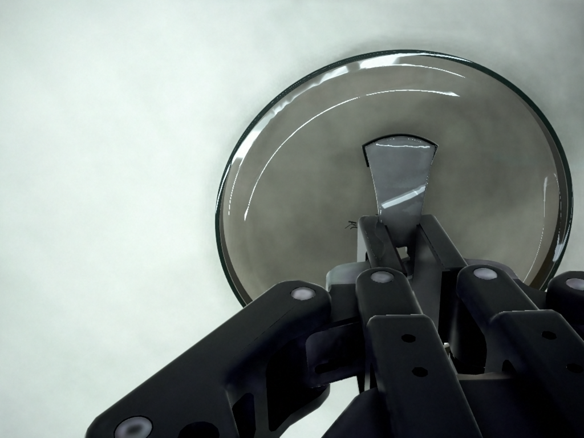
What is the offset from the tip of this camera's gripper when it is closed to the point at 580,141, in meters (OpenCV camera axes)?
(0.065, -0.034, 0.015)

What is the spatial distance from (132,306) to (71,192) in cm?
4.7

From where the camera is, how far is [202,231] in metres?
0.194

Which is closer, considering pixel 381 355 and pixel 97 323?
pixel 381 355

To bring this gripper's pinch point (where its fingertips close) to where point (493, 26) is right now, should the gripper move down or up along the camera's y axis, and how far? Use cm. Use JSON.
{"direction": "up", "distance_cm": 6.6}

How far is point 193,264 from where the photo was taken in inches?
7.84

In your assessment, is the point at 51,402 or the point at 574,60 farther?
the point at 51,402

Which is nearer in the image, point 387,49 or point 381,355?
point 381,355

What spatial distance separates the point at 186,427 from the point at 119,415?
0.011 metres

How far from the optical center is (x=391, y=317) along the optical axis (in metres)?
0.104

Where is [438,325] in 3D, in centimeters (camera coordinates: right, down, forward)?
(3.6, 2.7, 14.1)

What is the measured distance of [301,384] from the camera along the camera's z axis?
0.407 ft

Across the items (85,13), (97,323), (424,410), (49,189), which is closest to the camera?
(424,410)

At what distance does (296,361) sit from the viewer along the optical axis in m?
0.122

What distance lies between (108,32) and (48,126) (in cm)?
3.6

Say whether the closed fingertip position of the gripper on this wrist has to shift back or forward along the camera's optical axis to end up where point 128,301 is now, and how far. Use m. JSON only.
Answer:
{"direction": "forward", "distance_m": 0.031}

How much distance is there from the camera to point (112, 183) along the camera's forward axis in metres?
0.186

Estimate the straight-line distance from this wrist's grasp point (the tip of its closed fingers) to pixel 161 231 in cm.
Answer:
7.8

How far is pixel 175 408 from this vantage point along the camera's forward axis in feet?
0.292

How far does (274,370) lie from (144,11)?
0.358 feet

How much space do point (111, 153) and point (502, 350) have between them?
0.132m

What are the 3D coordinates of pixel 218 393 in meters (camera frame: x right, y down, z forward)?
(-0.012, 0.028, 0.092)

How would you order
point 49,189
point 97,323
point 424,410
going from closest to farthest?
point 424,410
point 49,189
point 97,323

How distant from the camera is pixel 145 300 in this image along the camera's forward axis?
0.204 m

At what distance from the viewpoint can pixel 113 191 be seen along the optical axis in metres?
0.187

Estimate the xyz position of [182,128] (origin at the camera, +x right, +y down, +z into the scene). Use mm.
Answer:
(-35, -29, 180)

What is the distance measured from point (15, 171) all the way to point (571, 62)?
18.0 centimetres
